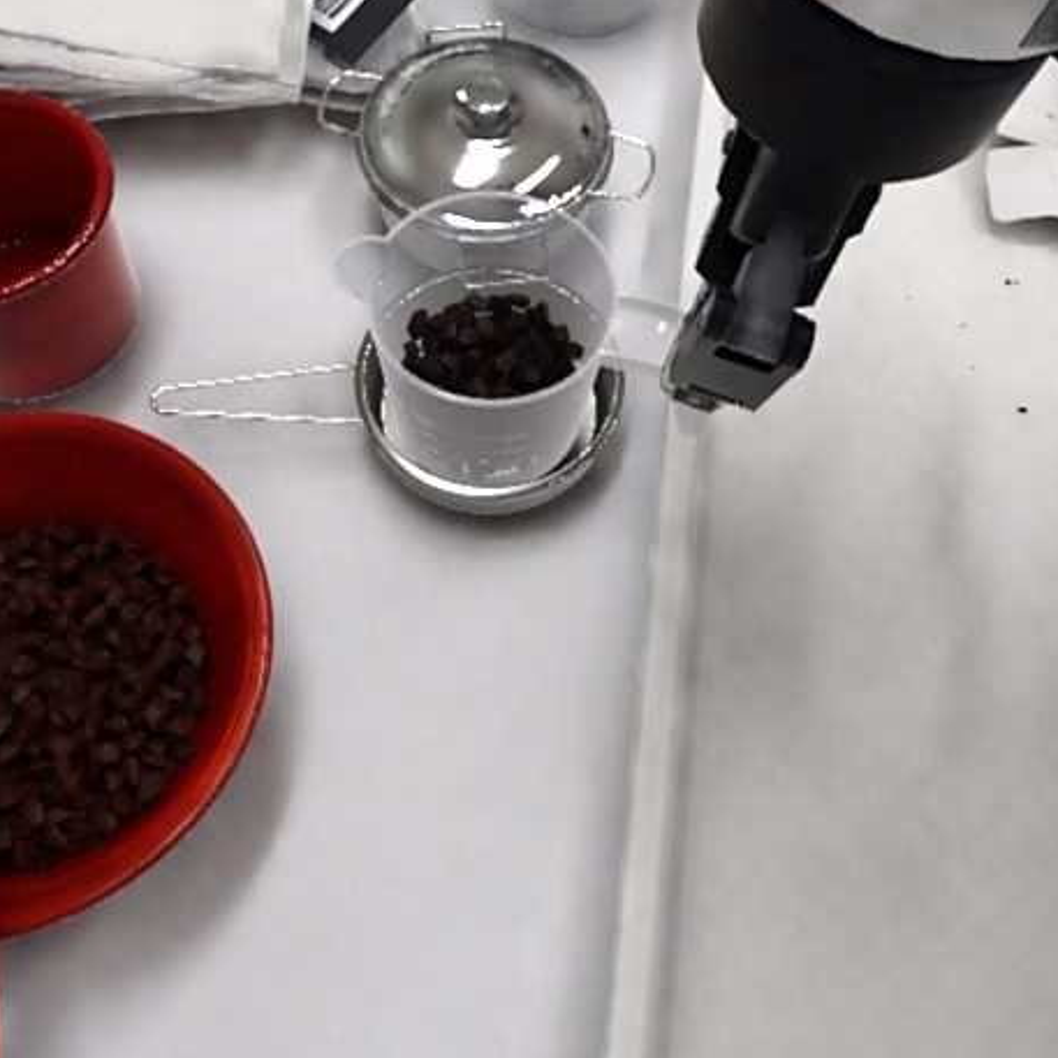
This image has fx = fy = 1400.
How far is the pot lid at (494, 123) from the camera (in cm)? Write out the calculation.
True size: about 9.6 cm
Endpoints: (361, 123), (608, 123)
Apparent size = 608 - 361 = 247 px
Distance = focal length * true size / apparent size = 1400 * 9.6 / 247 = 54.4 cm
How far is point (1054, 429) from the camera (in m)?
0.533
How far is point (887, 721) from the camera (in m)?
0.471
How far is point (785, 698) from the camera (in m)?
0.473
